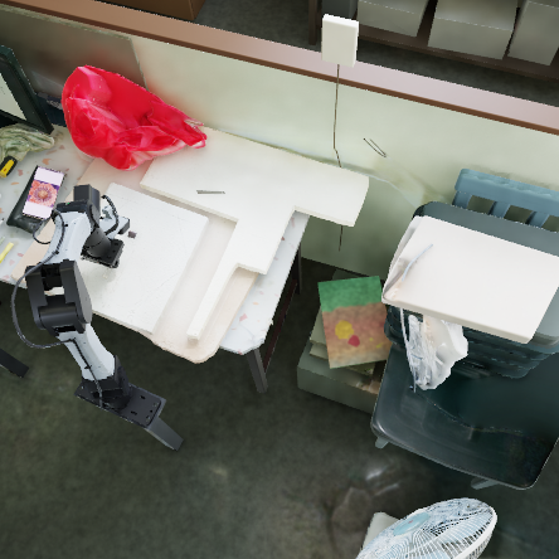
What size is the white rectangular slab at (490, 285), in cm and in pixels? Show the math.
True size ~ 35.3 cm
Opposite edges: (399, 257), (548, 303)
Size in the image = sqrt((548 - 399)**2 + (303 - 257)**2) = 156 px
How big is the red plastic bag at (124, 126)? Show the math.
True size ~ 31.5 cm
Opposite edges: (62, 93), (172, 152)
Size in the image = sqrt((172 - 62)**2 + (152 - 93)**2) = 125 px
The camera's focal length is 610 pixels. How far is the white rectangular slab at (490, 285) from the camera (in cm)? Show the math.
Distance from the camera = focal length * true size / size in the image = 610 * 35.3 / 156 = 138.0 cm
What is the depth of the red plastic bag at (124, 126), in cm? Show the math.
Distance from the camera = focal length * true size / size in the image = 610 * 31.5 / 125 = 153.7 cm
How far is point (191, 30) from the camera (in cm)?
149.3
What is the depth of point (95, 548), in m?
1.941
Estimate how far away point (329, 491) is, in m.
2.000
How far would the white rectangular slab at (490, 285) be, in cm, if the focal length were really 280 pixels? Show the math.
Distance from the camera = focal length * true size / size in the image = 280 * 35.3 / 156 = 63.4 cm
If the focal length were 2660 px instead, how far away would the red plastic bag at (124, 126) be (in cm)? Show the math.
Distance from the camera = focal length * true size / size in the image = 2660 * 31.5 / 125 = 670.3 cm
